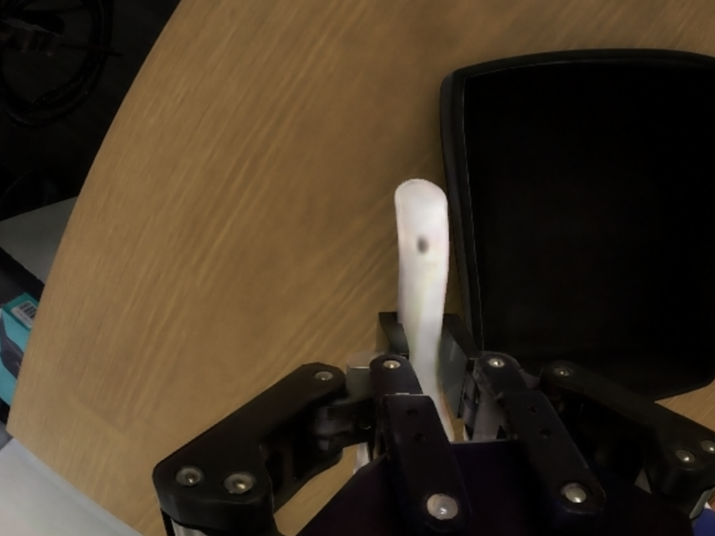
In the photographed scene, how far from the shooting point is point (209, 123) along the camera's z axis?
25.1cm

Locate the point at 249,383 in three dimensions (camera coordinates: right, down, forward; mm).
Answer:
(-71, 76, 302)

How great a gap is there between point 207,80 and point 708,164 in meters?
0.27

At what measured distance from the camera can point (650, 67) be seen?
205 millimetres

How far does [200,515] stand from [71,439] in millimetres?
363

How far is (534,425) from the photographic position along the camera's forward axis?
9.3 centimetres

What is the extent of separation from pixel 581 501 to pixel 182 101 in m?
0.26

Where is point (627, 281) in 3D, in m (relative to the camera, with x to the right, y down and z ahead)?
(0.155, 0.006, 0.244)

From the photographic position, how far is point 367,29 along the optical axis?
0.23 m

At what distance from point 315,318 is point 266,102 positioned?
0.420 ft

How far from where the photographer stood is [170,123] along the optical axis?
0.25m

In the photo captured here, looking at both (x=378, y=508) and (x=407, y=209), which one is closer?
(x=378, y=508)

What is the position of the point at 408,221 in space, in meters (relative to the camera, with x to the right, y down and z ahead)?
(0.017, -0.015, 0.154)

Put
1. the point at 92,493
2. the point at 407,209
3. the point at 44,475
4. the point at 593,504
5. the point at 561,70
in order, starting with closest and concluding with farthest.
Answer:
the point at 593,504, the point at 407,209, the point at 561,70, the point at 92,493, the point at 44,475

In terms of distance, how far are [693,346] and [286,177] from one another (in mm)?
249

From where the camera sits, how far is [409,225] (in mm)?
155

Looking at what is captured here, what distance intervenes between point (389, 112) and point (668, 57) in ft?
0.46

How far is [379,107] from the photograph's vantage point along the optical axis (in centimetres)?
24.0

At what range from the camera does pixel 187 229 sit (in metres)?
0.27

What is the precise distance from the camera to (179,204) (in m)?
0.27

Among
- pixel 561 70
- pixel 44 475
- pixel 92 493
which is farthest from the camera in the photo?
pixel 44 475

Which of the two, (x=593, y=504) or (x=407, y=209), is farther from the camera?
(x=407, y=209)

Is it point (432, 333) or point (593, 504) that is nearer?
point (593, 504)
